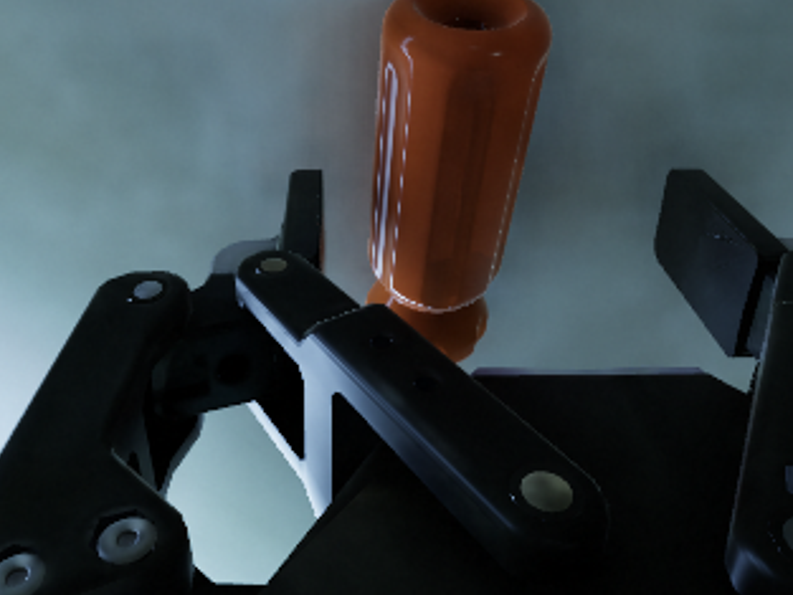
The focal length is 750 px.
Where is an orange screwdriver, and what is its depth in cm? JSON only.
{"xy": [426, 107], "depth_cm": 13.0}
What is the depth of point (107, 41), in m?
0.154
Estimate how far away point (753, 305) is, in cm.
12.8
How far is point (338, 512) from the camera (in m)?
0.078
